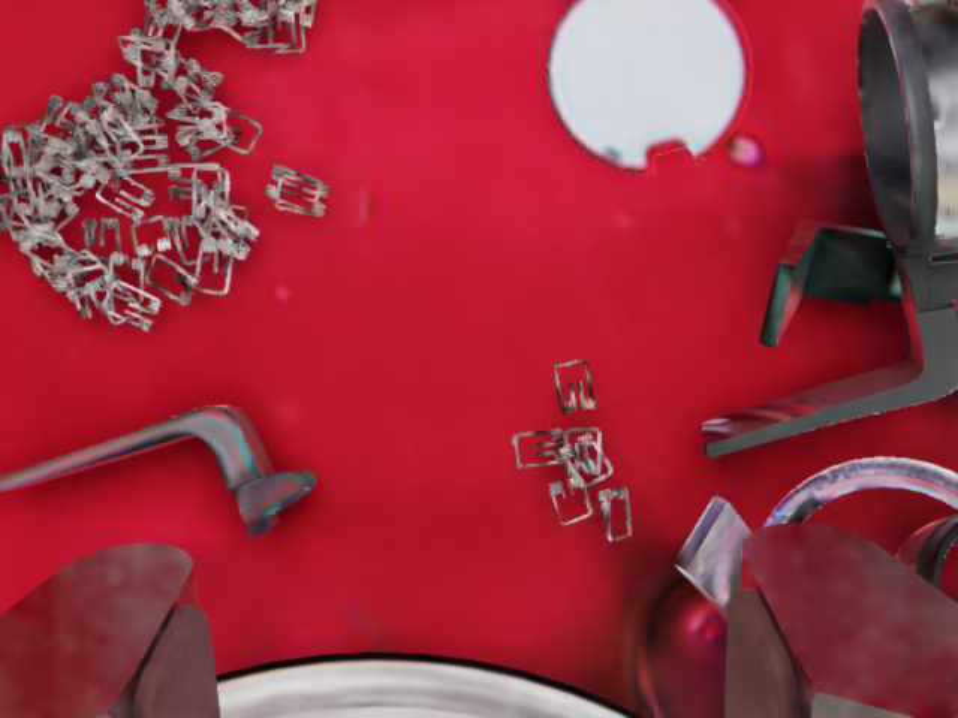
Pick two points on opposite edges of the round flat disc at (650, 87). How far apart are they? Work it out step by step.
Real size: about 6.0 cm
Endpoints: (547, 87), (751, 87)
Size in the image = 751 - 547 = 204 px
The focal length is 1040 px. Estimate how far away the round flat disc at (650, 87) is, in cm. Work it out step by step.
Depth = focal length * real size / size in the image = 1040 * 6.0 / 204 = 30.6 cm
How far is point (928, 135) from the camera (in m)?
0.233
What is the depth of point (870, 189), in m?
0.305
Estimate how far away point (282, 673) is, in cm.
24.5
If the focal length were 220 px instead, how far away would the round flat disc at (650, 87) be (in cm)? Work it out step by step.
Depth = focal length * real size / size in the image = 220 * 6.0 / 204 = 6.5 cm
